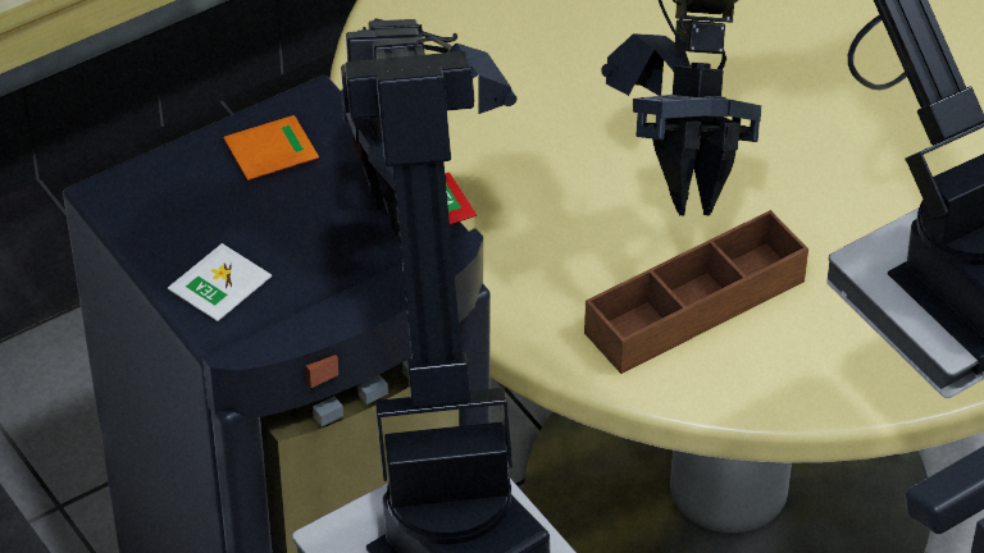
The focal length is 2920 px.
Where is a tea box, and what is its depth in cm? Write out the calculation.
Position in the image: (775, 259)
Edges: (592, 342), (799, 239)
Size in the image = √((799 - 592)² + (342 - 239)²) = 231 px
Real size ≈ 25.3 cm
Distance = focal length · real size / size in the image = 2920 · 25.3 / 231 = 319.8 cm
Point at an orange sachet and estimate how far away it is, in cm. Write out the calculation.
Position in the image: (288, 144)
Edges: (235, 158), (307, 136)
Size in the image = √((307 - 235)² + (158 - 136)²) = 75 px
Real size ≈ 7.5 cm
Distance = focal length · real size / size in the image = 2920 · 7.5 / 75 = 292.0 cm
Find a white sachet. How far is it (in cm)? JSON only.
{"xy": [226, 266], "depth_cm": 275.9}
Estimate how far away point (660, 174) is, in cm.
322.3
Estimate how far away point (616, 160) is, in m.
3.234
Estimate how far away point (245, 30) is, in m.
4.241
